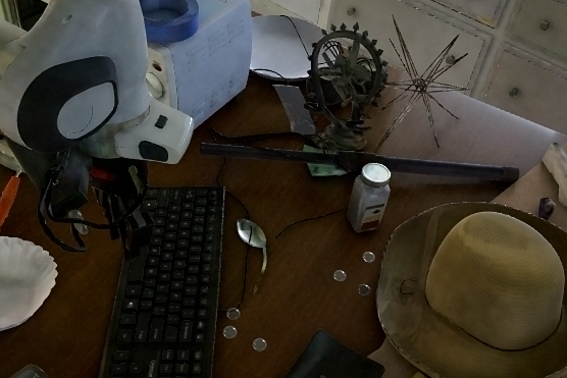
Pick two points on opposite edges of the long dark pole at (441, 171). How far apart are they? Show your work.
Actual span: about 32.2 cm
Edges: (336, 162), (518, 178)
Apparent span = sqrt((518 - 336)^2 + (178 - 162)^2) = 183 px
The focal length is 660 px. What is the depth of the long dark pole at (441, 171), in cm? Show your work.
Depth = focal length * actual span / apparent span = 660 * 32.2 / 183 = 116.1 cm
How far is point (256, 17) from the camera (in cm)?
134.9
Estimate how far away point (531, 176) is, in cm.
115.7
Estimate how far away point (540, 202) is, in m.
1.081
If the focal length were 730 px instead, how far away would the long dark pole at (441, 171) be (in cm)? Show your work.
Depth = focal length * actual span / apparent span = 730 * 32.2 / 183 = 128.4 cm
